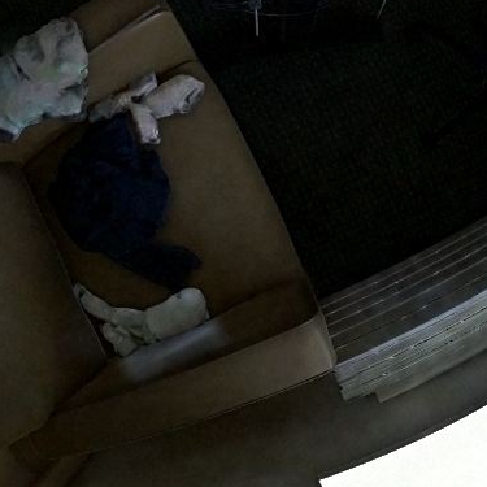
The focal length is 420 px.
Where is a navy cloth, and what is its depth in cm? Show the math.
Position in the image: (92, 194)
Edges: (64, 231), (156, 151)
Apparent size = √((156 - 64)² + (231 - 151)²) = 122 px
True size ≈ 26.9 cm
Depth = focal length · true size / apparent size = 420 · 26.9 / 122 = 92.6 cm
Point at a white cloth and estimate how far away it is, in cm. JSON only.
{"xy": [130, 326], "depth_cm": 94.0}
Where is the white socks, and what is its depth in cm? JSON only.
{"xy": [182, 101], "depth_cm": 85.6}
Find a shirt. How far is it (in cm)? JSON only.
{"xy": [26, 77], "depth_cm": 67.8}
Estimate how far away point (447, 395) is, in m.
0.616
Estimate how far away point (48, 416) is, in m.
0.773
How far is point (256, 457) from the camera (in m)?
0.756
